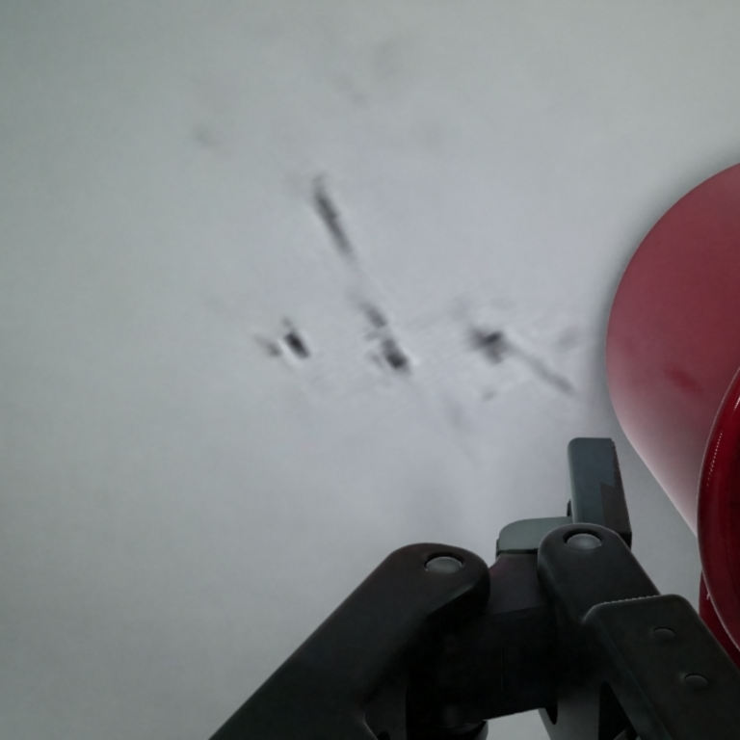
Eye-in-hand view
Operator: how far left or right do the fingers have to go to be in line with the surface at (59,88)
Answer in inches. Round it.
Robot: 5 in to the left
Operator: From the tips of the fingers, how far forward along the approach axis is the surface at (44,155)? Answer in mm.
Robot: 57 mm
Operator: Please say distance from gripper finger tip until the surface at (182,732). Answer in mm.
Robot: 162 mm
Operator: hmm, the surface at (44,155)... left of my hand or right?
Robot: left
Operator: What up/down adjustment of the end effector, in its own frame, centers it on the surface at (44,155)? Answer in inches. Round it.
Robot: 2 in up
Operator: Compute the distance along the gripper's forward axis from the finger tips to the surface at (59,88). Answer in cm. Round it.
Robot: 6 cm
